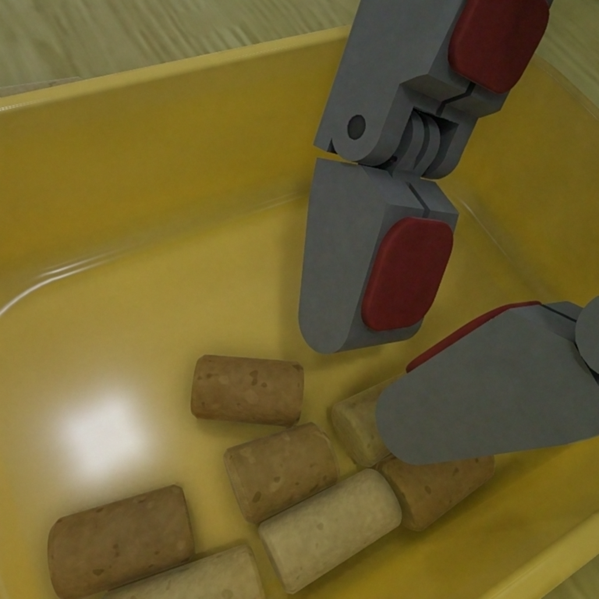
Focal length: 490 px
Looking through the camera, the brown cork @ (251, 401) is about 15 cm away.
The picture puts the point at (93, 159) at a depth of 16 cm.
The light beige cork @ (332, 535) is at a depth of 13 cm.
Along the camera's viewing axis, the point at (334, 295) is 13 cm out.
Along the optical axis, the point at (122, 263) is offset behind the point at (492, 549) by 7 cm.
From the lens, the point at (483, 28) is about 10 cm away.
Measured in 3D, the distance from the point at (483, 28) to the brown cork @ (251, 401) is 11 cm.
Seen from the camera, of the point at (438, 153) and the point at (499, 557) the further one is the point at (438, 153).
